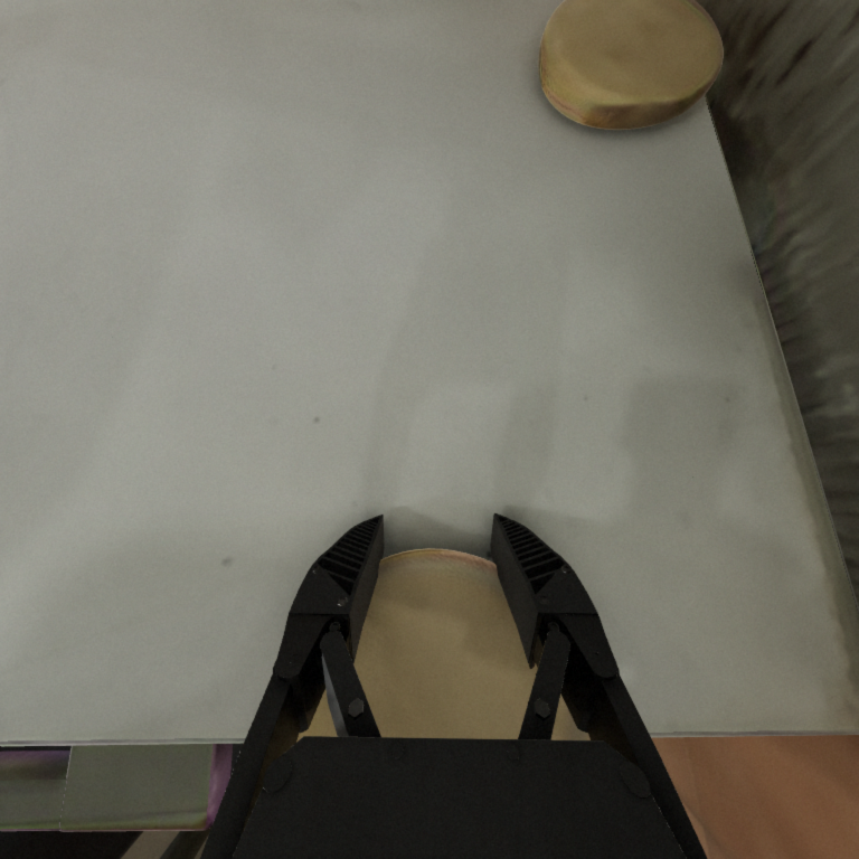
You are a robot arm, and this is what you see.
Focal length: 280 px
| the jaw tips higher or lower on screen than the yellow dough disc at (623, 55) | Lower |
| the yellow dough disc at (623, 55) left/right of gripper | Right |
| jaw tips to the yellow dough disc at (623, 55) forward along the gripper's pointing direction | 17 centimetres |
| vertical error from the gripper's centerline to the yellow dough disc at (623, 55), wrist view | Up: 32 centimetres |
